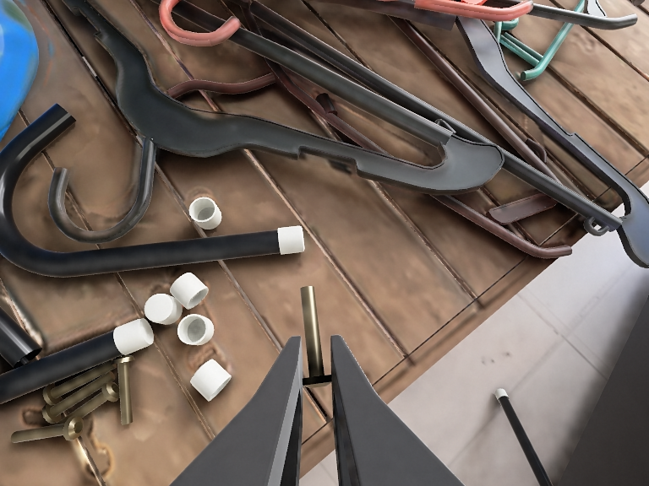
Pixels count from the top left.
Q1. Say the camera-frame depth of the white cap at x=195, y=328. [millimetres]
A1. 185 mm.

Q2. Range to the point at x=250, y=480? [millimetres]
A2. 52 mm.

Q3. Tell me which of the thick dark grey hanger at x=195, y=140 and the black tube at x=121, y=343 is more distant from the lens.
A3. The thick dark grey hanger.

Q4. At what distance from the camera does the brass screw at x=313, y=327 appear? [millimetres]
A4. 113 mm.

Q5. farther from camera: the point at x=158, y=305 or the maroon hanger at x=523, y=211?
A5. The maroon hanger at x=523, y=211.

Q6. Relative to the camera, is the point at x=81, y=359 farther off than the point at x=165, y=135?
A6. No.

